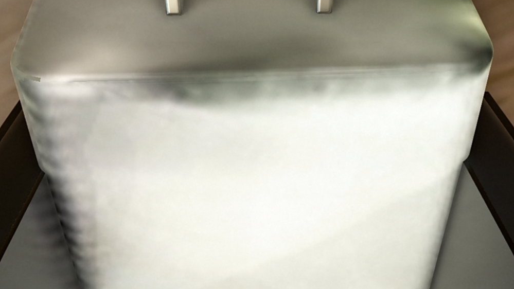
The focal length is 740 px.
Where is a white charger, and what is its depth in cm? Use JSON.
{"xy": [249, 237], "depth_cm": 7.0}
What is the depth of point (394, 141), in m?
0.06
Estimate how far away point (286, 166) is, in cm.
6.4
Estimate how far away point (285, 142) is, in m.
0.06
